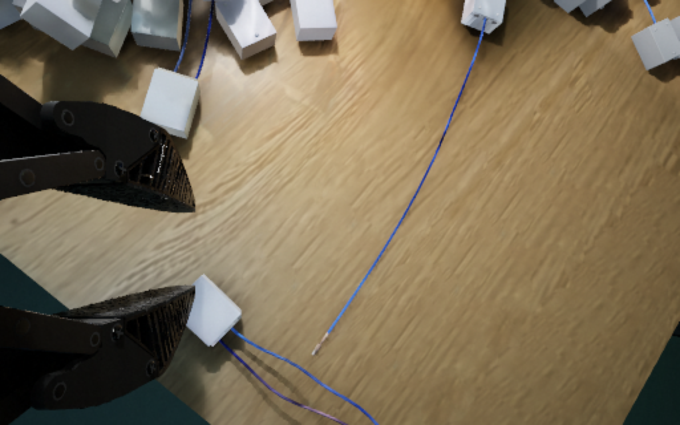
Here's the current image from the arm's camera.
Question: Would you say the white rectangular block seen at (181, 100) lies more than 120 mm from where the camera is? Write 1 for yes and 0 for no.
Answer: 1

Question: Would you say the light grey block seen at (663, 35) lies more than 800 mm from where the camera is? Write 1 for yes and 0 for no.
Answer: 0

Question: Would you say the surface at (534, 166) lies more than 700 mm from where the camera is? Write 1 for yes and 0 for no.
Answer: 0

